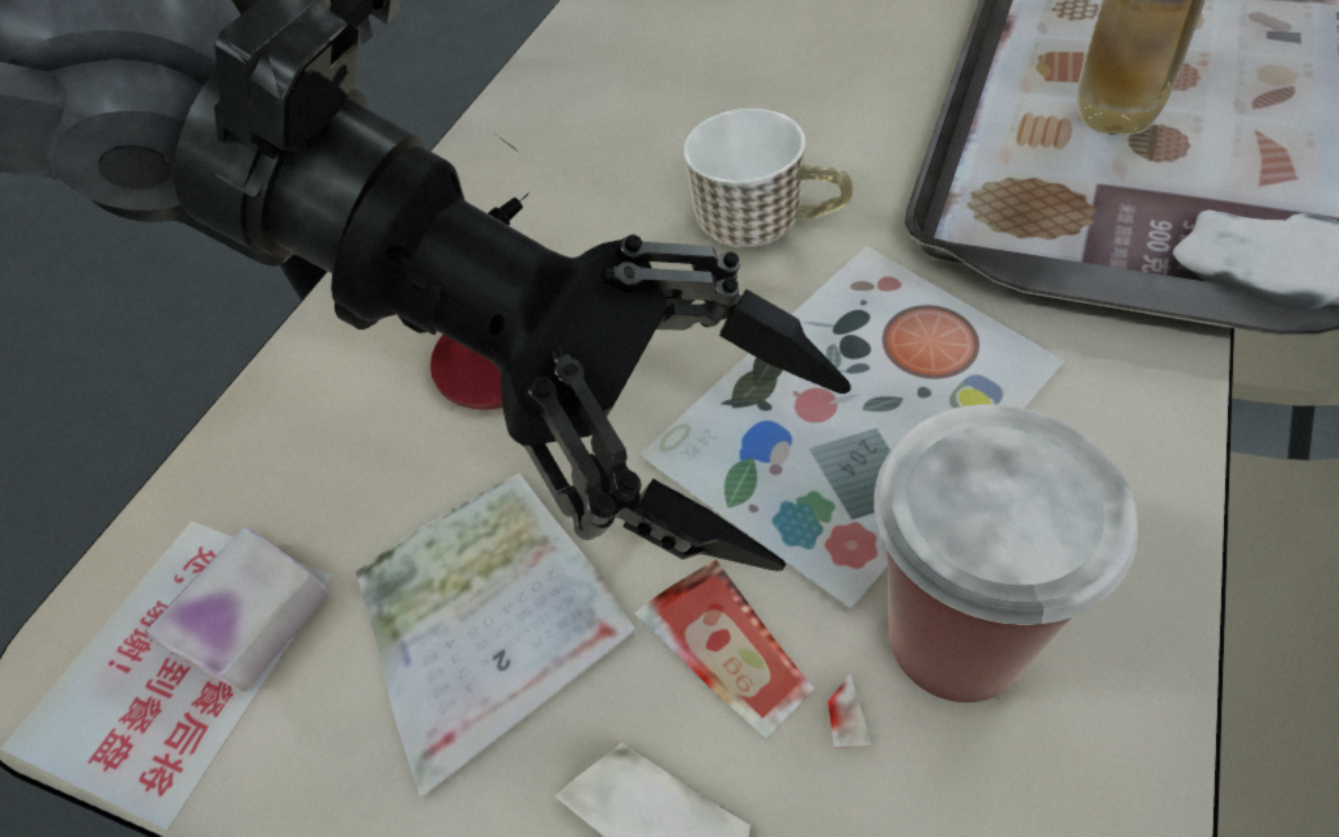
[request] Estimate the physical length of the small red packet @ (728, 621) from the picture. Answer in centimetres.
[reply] 8.6 centimeters
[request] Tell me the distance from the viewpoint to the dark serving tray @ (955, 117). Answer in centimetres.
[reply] 64.0 centimeters
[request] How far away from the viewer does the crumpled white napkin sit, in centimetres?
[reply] 50.2 centimeters
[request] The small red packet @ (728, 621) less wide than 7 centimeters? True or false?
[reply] true
